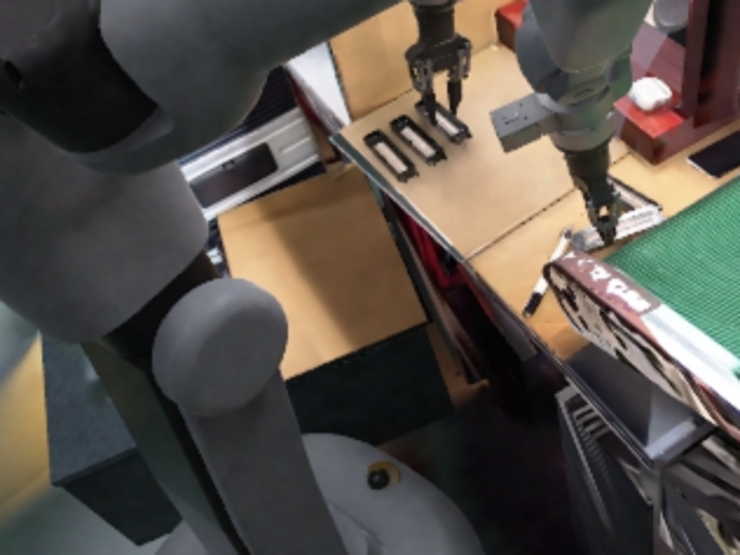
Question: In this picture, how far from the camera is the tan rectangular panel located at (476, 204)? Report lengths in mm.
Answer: 1118mm

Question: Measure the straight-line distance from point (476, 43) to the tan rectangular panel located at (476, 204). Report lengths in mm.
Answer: 353mm

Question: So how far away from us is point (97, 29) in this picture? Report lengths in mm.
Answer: 475mm

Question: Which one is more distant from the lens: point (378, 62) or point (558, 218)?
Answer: point (378, 62)

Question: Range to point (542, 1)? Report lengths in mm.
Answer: 643mm

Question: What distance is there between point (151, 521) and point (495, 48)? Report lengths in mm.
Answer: 1149mm

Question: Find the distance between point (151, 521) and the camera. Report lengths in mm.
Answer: 1738mm

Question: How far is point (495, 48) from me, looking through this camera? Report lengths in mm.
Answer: 1335mm

